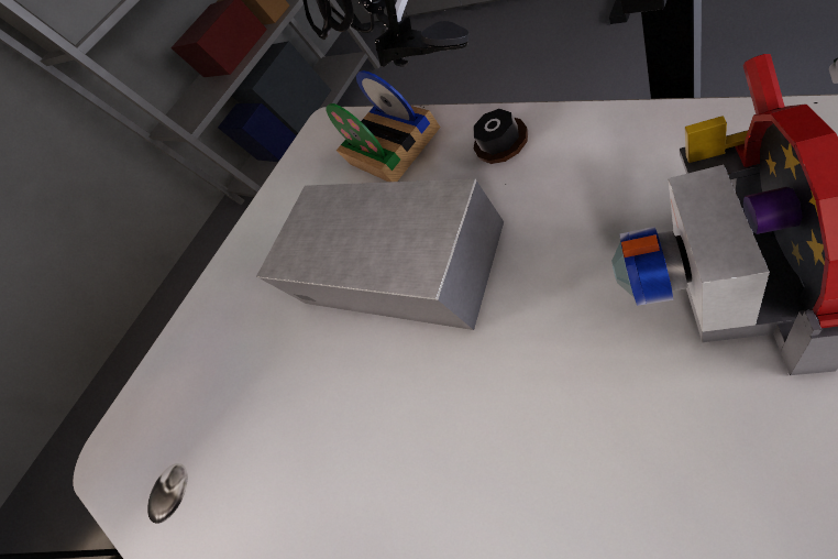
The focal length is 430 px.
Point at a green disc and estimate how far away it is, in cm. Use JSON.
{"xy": [365, 143], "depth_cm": 70.0}
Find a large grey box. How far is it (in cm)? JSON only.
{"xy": [353, 233], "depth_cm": 53.8}
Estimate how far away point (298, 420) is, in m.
0.545
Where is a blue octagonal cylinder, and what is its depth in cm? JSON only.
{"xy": [647, 276], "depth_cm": 35.0}
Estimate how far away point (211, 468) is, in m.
0.564
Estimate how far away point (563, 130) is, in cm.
61.1
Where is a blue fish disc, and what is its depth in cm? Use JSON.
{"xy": [395, 107], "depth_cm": 71.1}
